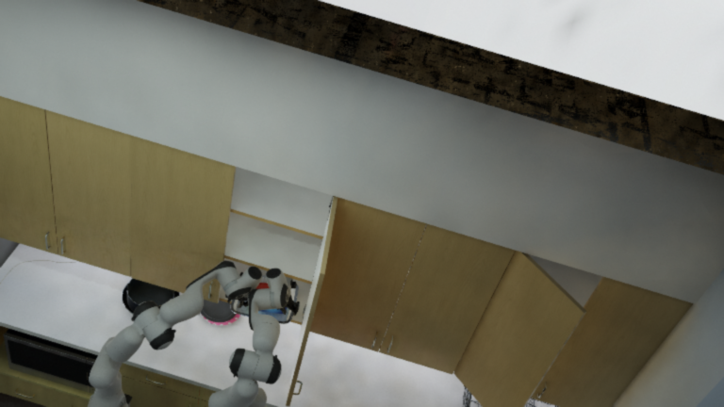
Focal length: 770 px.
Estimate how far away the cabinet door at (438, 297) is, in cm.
346.0
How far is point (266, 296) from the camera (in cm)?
344.2
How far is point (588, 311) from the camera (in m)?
3.30
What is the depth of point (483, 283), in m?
3.32
